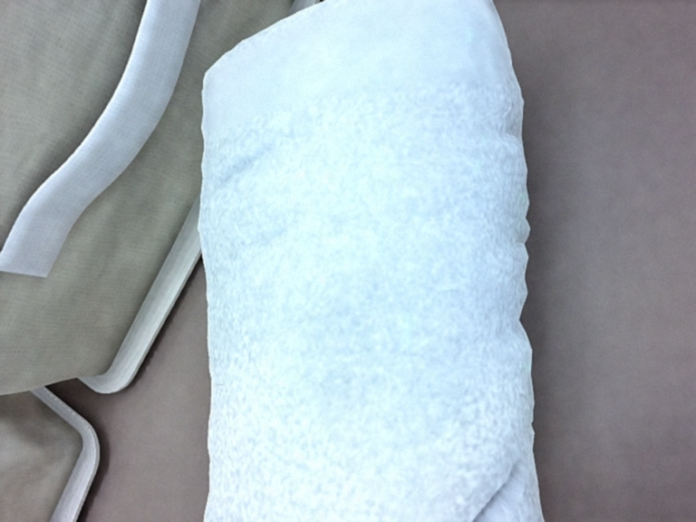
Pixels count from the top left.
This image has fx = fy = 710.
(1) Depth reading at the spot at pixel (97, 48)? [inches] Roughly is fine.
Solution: 8 inches
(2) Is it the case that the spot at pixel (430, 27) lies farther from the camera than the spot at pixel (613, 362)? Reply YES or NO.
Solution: NO
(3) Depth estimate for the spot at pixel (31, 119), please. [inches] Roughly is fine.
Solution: 7 inches
